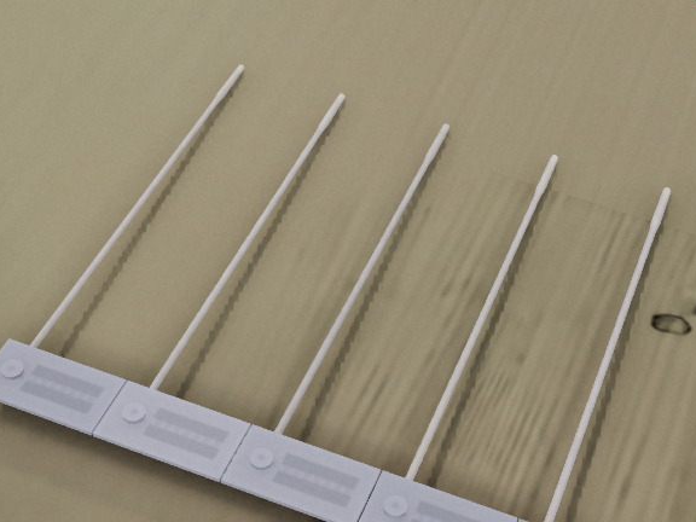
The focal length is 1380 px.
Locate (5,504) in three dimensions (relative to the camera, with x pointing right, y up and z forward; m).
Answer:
(-0.094, -0.067, 0.378)

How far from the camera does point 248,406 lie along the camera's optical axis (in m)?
0.400

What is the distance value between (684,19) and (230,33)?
170mm

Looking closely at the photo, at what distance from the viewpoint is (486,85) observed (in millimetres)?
491

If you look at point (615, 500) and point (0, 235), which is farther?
point (0, 235)

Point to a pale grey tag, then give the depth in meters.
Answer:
(50, 382), 0.391 meters

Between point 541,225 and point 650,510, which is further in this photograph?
point 541,225

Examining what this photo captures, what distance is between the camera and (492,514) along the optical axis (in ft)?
1.200

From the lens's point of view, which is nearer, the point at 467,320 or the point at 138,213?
the point at 467,320

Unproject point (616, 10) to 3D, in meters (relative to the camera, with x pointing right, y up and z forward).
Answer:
(0.102, 0.095, 0.519)

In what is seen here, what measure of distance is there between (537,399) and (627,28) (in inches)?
6.89

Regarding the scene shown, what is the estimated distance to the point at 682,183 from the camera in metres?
0.461

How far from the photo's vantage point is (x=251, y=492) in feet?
1.209

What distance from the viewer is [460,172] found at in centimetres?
46.3

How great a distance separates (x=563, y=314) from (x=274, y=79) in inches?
5.55

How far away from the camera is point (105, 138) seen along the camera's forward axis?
0.471 metres

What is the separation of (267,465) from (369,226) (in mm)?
103

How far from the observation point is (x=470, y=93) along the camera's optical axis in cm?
48.8
